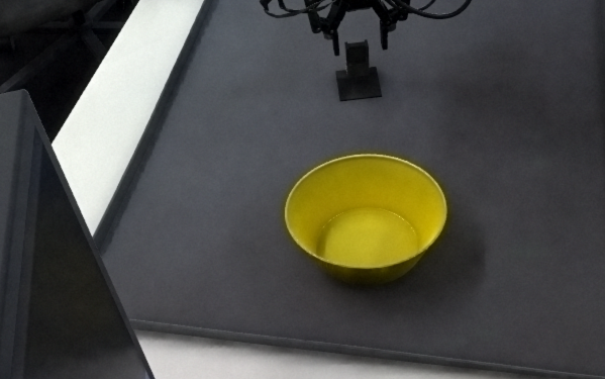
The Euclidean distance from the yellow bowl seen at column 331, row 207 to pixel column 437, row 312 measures 19 centimeters.
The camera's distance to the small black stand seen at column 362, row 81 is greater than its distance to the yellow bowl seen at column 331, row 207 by 19 centimeters.
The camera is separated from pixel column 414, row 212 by 103 centimeters.
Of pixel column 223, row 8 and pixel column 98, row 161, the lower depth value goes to pixel column 98, row 161.
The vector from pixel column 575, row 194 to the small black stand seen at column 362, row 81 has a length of 34 centimeters.
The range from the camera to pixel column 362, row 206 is 106 centimeters.
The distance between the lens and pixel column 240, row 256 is 103 centimeters.
